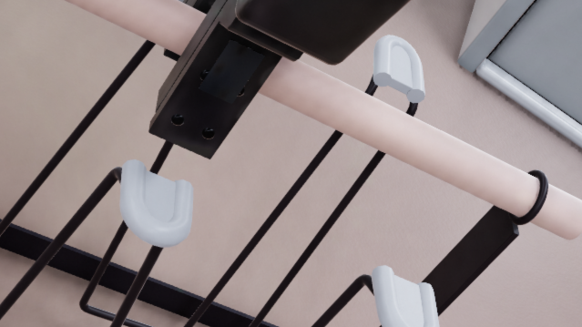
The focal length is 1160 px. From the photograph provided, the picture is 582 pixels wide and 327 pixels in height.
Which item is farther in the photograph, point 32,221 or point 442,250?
point 442,250

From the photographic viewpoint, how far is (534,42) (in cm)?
78.1

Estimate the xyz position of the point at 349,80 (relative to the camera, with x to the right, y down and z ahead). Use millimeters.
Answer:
(36, -51, 707)

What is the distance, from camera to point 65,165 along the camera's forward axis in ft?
1.728

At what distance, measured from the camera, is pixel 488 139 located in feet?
2.457

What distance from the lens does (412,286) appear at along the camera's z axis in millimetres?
323

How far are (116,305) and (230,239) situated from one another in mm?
83

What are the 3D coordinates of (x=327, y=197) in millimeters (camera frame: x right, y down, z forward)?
(19, 18, 614)

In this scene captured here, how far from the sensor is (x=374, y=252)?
602 mm

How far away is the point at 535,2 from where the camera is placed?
768 millimetres

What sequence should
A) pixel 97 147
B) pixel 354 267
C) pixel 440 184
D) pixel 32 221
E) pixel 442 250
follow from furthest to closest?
1. pixel 440 184
2. pixel 442 250
3. pixel 354 267
4. pixel 97 147
5. pixel 32 221

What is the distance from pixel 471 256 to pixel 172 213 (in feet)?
0.406

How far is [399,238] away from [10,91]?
0.713 feet

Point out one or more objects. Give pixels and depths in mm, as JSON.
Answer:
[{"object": "cup holder", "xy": [157, 215], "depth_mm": 287}]

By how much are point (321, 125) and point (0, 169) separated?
21.1 centimetres

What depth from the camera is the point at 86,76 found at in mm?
578

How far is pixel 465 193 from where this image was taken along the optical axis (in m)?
0.689

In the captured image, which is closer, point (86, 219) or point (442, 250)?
point (86, 219)
